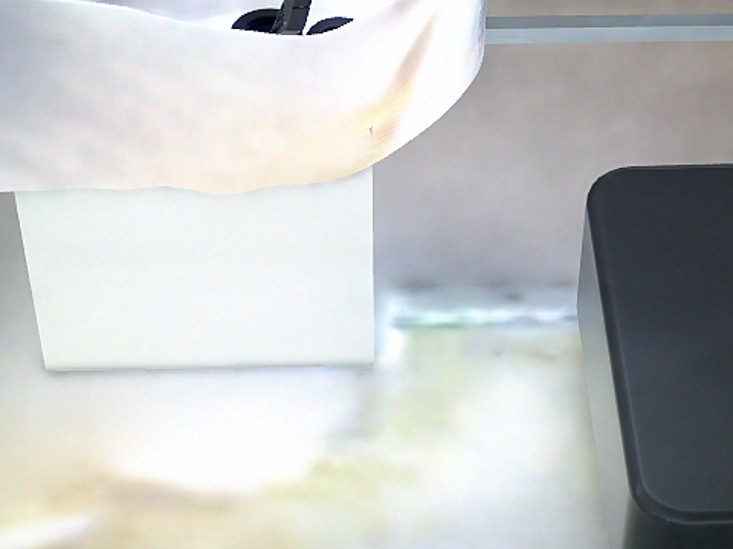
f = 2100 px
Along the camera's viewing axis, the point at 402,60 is 266 cm out.
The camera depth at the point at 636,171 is 285 cm.
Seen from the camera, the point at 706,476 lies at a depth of 248 cm.
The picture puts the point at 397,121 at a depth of 272 cm.
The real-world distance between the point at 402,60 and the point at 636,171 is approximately 39 cm.
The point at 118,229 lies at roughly 282 cm from the camera.
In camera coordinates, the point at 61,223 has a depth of 281 cm.
